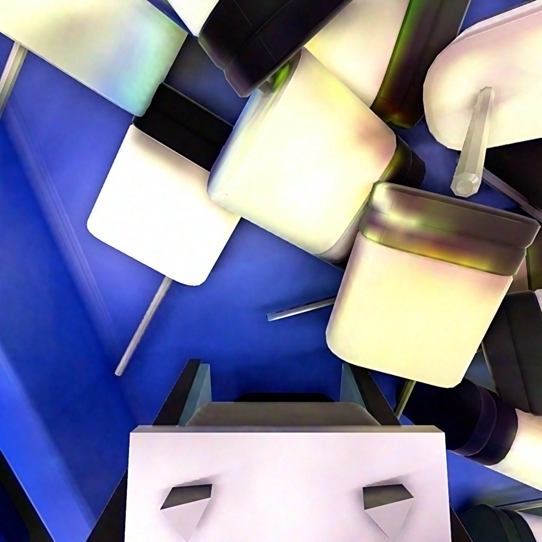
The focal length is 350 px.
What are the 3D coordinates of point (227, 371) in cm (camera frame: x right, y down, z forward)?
(-1.7, 3.9, 13.2)

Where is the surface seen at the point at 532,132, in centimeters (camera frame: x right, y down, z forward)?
(5.0, -2.6, 6.6)

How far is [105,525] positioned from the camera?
2.45 inches

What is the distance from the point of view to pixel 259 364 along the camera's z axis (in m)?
0.131

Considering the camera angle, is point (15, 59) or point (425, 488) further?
point (15, 59)

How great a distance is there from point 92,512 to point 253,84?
0.132m

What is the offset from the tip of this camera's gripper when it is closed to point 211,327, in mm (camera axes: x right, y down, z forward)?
(-23, -24, 7)

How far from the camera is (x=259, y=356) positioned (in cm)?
13.1

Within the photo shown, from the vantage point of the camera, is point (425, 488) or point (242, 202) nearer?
point (425, 488)

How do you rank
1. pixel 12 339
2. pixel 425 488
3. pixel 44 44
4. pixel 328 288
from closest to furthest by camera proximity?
pixel 425 488 → pixel 44 44 → pixel 12 339 → pixel 328 288

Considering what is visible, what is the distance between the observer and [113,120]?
0.108 meters

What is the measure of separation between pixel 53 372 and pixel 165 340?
3.6 centimetres

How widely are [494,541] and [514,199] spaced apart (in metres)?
0.126

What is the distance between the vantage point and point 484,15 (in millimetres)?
100

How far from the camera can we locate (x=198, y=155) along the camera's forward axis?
0.301ft

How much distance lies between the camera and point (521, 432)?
96 mm

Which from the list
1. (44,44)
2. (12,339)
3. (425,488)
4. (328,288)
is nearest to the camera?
(425,488)

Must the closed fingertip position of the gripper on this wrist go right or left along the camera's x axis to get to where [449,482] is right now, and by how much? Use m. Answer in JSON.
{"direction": "right", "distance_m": 0.075}

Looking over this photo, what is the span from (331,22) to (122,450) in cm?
14.9

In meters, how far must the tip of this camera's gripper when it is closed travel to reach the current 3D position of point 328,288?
0.043

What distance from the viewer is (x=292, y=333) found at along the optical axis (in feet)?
0.420

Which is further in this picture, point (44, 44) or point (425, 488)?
point (44, 44)

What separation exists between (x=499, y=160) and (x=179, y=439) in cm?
10.0

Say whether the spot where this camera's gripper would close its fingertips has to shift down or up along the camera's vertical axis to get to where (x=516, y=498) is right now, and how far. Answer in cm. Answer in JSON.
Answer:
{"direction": "down", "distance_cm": 5.4}

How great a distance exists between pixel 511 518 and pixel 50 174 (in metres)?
0.206

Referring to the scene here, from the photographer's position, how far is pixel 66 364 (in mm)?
111

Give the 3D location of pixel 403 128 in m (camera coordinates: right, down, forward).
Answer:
(0.038, -0.041, 0.100)
